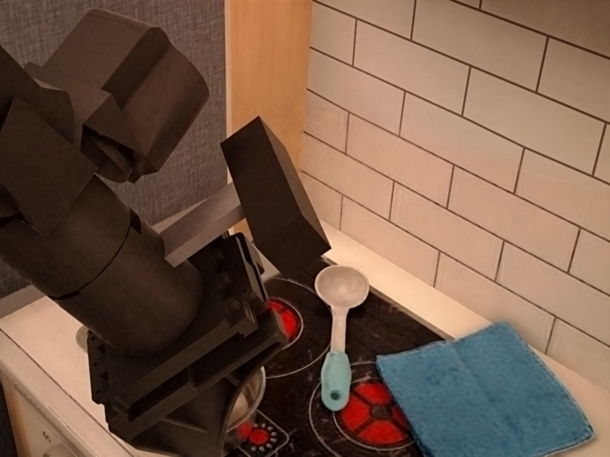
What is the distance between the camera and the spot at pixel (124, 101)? 39.7 centimeters
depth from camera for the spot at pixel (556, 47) 52.3 centimeters
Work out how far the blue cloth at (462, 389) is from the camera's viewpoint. 58.3 centimeters
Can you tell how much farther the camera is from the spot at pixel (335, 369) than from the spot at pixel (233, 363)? 15.4 centimeters
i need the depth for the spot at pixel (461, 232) 63.9 centimeters
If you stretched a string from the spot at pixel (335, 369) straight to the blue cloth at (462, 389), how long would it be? 8.4 centimeters
